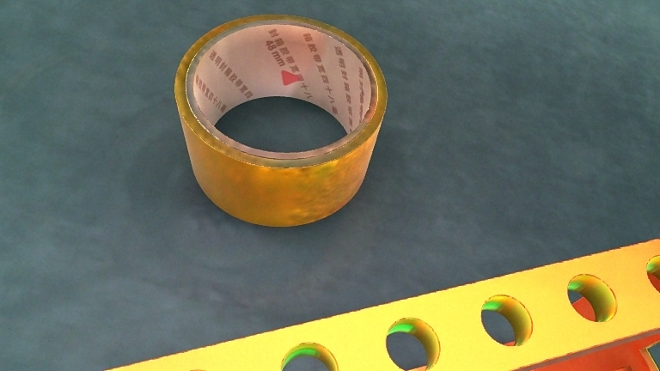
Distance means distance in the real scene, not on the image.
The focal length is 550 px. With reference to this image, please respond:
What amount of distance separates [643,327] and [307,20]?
0.619ft

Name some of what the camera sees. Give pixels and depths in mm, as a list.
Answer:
- yellow tape roll (356, 78): 257 mm

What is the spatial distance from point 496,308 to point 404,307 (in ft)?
0.09

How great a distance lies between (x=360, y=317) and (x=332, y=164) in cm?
9.8

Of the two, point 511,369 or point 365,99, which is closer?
point 511,369

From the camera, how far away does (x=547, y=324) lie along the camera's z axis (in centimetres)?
13.3

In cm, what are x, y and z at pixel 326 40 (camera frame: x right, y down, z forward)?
(-0.2, -6.8, 25.7)

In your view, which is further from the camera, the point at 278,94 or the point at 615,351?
the point at 278,94

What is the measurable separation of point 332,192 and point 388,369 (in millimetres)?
124

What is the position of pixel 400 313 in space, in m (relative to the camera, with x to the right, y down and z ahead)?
(0.017, 0.031, 0.130)

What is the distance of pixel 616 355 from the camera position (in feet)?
0.60

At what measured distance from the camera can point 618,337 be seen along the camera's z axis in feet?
0.44

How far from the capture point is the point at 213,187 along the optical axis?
9.51 inches

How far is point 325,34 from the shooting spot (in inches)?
10.01

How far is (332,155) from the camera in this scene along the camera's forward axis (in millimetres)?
217

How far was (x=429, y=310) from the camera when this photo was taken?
0.13m

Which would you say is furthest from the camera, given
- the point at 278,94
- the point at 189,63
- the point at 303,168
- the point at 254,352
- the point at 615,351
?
the point at 278,94

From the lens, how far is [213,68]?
0.826ft
